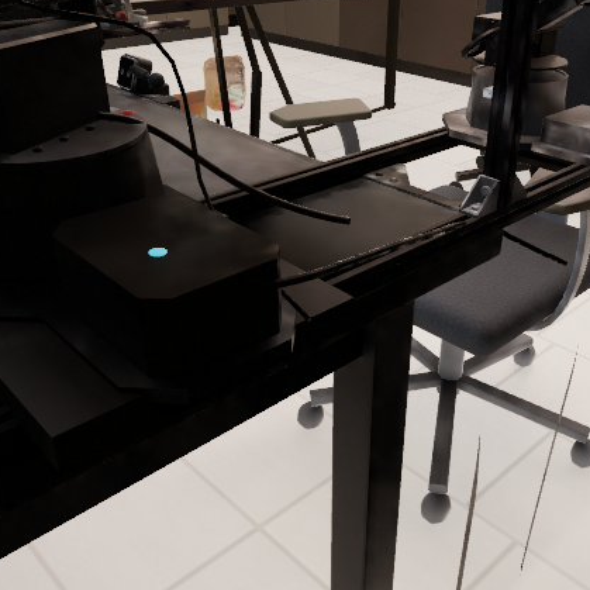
The picture puts point (95, 171) at a depth of 41 centimetres.
In camera coordinates, point (361, 542) has a depth of 69 centimetres.
The camera is separated from point (142, 417) by 34 centimetres.
The vector from point (361, 542) to point (376, 271) has a length of 32 centimetres.
A straight line from point (570, 258) to point (95, 171) would be 103 centimetres long.
Between point (104, 442) and point (570, 258), the lens is nearest to point (104, 442).
In the depth comparison of point (376, 271) and point (154, 247), the closer one is point (154, 247).
